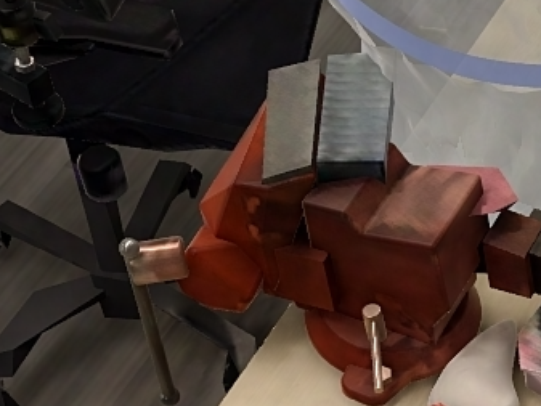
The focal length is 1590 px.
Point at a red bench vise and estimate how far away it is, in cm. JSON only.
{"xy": [384, 284], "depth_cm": 120.0}
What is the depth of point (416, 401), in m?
1.232
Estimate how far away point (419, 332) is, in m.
1.226
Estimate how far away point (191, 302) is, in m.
2.347
